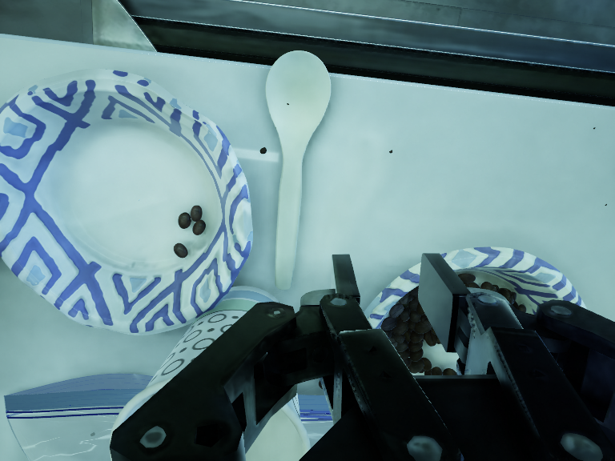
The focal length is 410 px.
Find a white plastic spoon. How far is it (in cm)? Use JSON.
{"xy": [303, 98], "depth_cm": 24.2}
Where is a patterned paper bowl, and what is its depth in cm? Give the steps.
Pixel: (83, 196)
Edges: (126, 72), (126, 333)
Size in the image = 333 - 72 = 261 px
Real size ≈ 15.0 cm
Depth = focal length * real size / size in the image = 410 * 15.0 / 261 = 23.6 cm
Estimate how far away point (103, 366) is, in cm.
30.2
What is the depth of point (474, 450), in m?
0.074
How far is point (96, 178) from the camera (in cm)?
25.7
